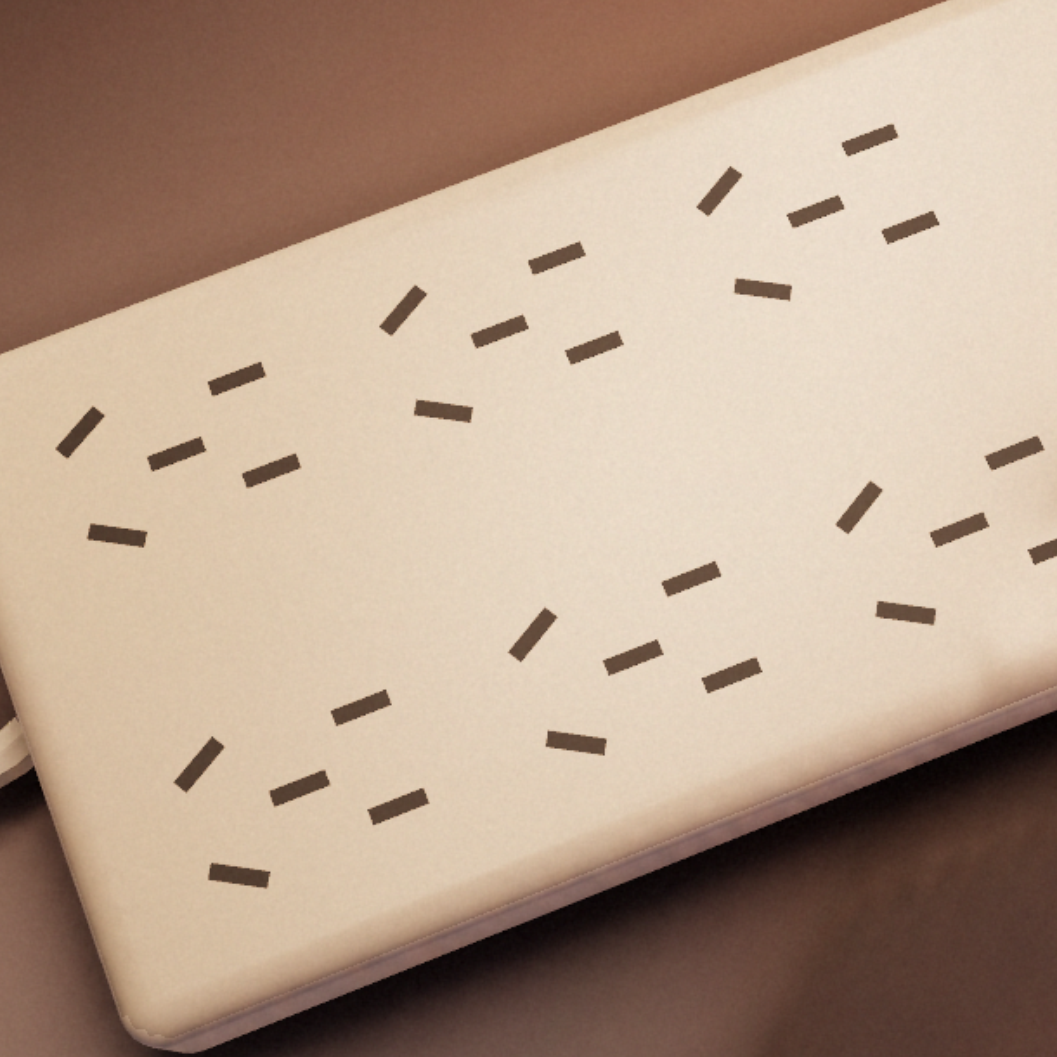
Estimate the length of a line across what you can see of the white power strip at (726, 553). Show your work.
True size ≈ 8.8 cm
Edges: (572, 140), (820, 803)
Size in the image = √((820 − 572)² + (803 − 140)²) = 708 px
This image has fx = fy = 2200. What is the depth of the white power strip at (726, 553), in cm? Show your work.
Depth = focal length × true size / size in the image = 2200 × 8.8 / 708 = 27.3 cm
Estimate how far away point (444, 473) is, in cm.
26.6
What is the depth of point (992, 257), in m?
0.271
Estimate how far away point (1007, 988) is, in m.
0.278
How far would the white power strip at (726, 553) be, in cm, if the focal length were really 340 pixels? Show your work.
Depth = focal length × true size / size in the image = 340 × 8.8 / 708 = 4.2 cm
